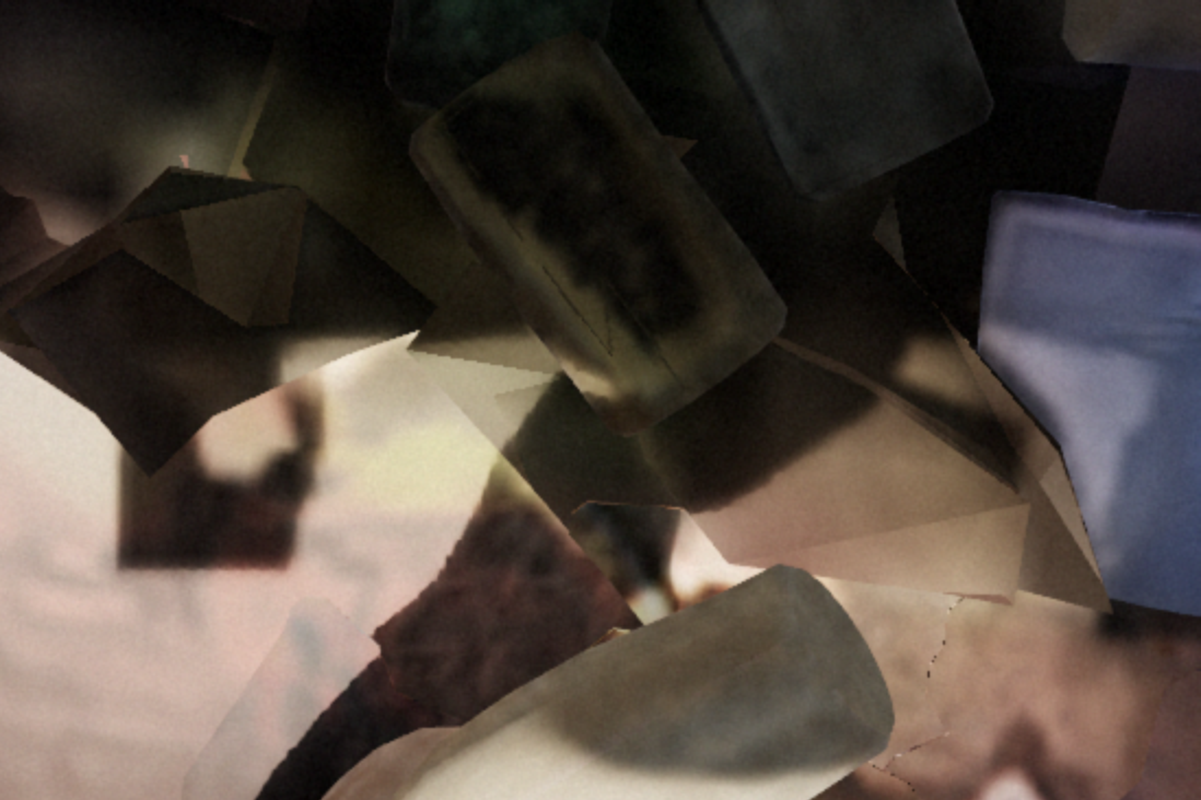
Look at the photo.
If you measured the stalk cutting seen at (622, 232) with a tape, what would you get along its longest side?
about 0.028m
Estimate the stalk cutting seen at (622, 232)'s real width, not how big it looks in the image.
about 0.016m
